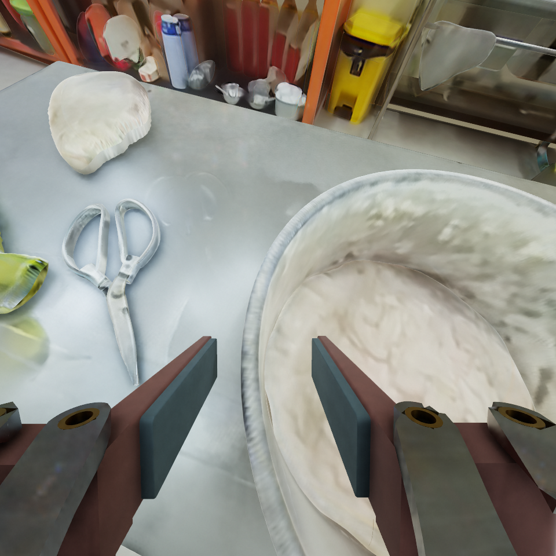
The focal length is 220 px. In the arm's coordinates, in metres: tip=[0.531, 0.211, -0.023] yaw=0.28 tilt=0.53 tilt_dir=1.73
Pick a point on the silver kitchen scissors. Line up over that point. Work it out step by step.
Silver kitchen scissors: at (135, 263)
Going straight down, the gripper lands at: (263, 361)
Gap right in the image ≈ -0.132 m
Gap up in the image ≈ 0.103 m
Image right, in the arm's axes = (cos(yaw), sin(yaw)) = (cos(0.28), sin(0.28)) = (0.961, 0.276)
Image up, in the arm's axes = (-sin(yaw), cos(yaw)) = (-0.276, 0.961)
Move = gap right × image right + gap up × image up = -0.132 × (0.961, 0.276) + 0.103 × (-0.276, 0.961) = (-0.155, 0.063) m
New position = tip + move = (0.531, 0.211) + (-0.155, 0.063) = (0.376, 0.274) m
Length of the move = √((-0.155)² + 0.063²) = 0.167 m
Lined up to begin with (within 0.02 m)? 0.167 ≥ 0.02, so no
